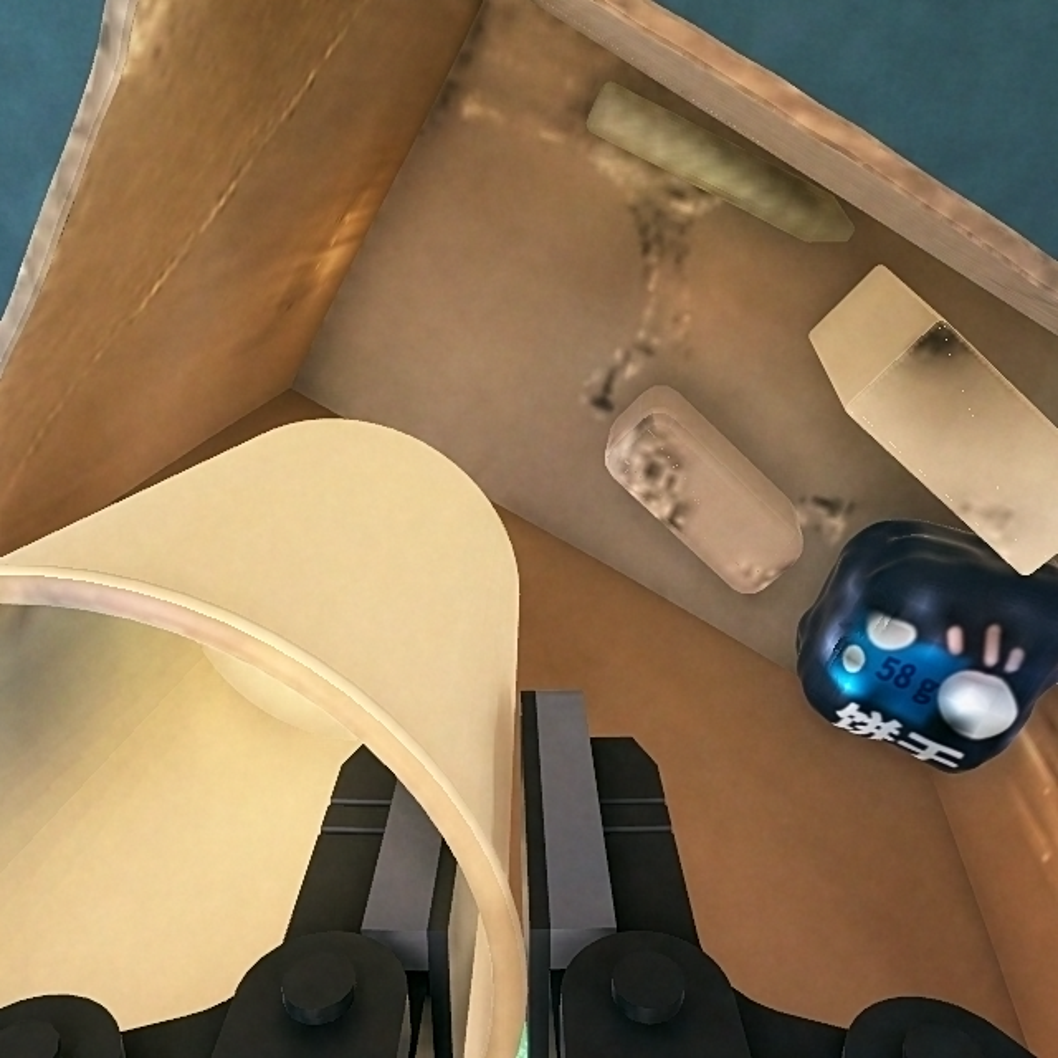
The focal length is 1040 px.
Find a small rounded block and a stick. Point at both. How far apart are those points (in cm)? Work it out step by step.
Small rounded block: at (724, 534), depth ≈ 27.2 cm
Stick: at (776, 189), depth ≈ 25.7 cm
Gap in the image plane ≈ 8.6 cm
Depth gap = 27.2 − 25.7 = 1.5 cm
Total distance = √(gap in the image plane² + depth gap²) = √(8.6² + 1.5²) = 8.7 cm
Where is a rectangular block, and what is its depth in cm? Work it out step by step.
Position in the image: (891, 336)
Edge pixels: (907, 469), (1000, 373)
Size in the image = √((1000 − 907)² + (469 − 373)²) = 134 px
True size ≈ 2.6 cm
Depth = focal length × true size / size in the image = 1040 × 2.6 / 134 = 20.2 cm
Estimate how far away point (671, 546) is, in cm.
31.1
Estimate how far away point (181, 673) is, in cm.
15.7
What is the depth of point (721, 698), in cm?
28.2
